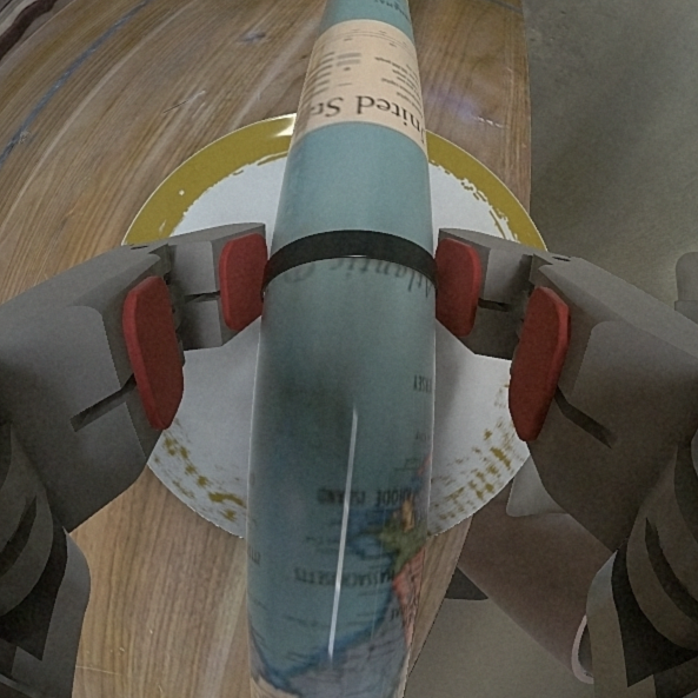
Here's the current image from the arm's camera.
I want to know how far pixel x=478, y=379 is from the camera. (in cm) about 18.8 cm
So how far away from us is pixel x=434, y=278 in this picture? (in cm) about 11.6 cm
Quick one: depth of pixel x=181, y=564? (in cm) about 15.7 cm
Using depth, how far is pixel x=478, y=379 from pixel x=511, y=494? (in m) about 0.326 m
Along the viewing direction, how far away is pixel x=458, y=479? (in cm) about 17.1 cm
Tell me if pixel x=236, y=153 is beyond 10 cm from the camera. yes
